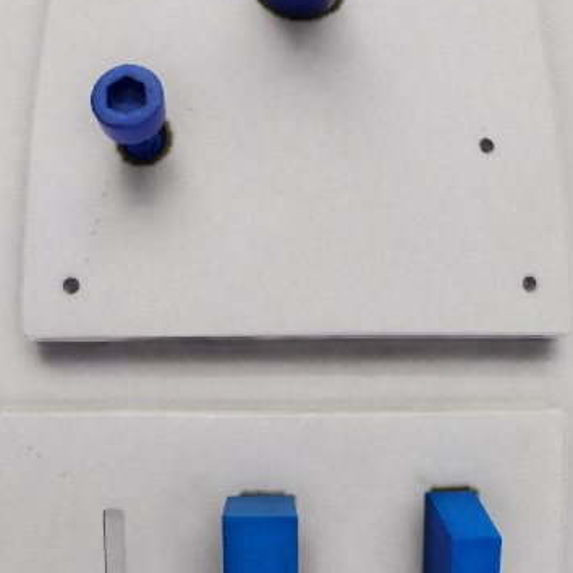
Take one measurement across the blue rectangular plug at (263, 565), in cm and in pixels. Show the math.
Actual size ≈ 1.2 cm
Endpoints: (223, 565), (297, 565)
Apparent size = 297 - 223 = 74 px
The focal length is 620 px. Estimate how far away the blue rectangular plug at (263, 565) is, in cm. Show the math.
Depth = focal length · actual size / apparent size = 620 · 1.2 / 74 = 10.1 cm
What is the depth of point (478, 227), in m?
0.115
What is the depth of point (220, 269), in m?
0.114
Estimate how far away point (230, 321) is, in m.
0.114
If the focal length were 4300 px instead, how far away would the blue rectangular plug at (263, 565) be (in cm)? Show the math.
Depth = focal length · actual size / apparent size = 4300 · 1.2 / 74 = 69.7 cm
